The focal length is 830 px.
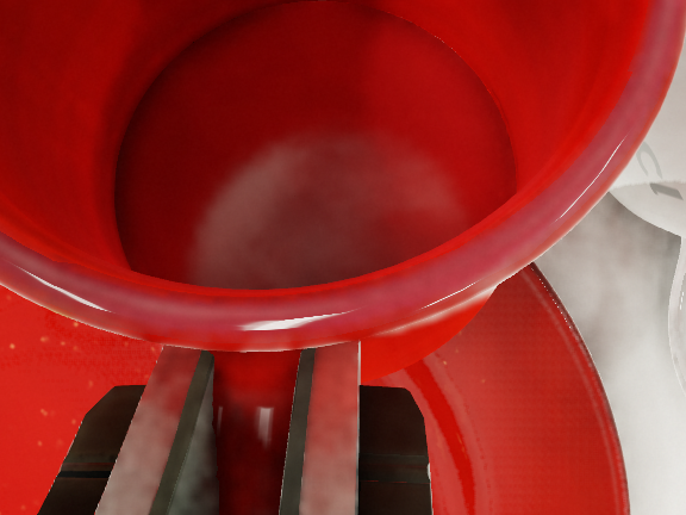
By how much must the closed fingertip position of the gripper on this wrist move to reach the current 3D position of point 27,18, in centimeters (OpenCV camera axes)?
(-3.6, -5.3, 2.0)

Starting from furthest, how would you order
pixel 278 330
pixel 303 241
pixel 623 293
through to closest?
pixel 623 293 → pixel 303 241 → pixel 278 330

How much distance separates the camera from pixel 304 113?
16.5cm

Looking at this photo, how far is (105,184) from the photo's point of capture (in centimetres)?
15.7

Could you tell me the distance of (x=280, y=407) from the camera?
90 millimetres

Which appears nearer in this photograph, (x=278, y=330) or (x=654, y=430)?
(x=278, y=330)

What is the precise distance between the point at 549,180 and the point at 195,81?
0.348 ft

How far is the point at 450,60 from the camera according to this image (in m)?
0.167

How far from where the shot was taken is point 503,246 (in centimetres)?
7.6

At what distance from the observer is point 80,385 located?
0.732 ft

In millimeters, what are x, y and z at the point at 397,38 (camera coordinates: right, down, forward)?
(11, -44, 168)

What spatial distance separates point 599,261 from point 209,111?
0.114 metres

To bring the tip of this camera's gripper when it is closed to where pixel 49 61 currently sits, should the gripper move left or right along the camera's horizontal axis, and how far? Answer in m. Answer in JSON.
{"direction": "left", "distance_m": 0.036}

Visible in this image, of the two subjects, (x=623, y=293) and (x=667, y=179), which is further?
(x=623, y=293)

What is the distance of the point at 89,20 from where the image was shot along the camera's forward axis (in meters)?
0.139

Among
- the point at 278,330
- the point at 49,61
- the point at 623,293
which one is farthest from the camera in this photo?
the point at 623,293

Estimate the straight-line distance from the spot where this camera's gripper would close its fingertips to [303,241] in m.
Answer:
0.059

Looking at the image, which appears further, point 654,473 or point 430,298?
point 654,473

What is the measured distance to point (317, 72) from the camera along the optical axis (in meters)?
0.167

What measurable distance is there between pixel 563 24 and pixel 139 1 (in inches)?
2.97

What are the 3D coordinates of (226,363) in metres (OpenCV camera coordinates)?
(-0.013, 0.012, 0.092)

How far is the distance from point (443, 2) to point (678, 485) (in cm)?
15.8

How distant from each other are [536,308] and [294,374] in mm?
120

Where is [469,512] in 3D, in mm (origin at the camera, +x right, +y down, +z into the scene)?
(35, 69, 225)

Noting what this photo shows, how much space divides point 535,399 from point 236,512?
0.432 feet

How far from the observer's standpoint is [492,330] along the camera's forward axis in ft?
0.672

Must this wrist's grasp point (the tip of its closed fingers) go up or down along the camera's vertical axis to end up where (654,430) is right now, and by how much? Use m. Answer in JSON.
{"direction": "down", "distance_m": 0.031}
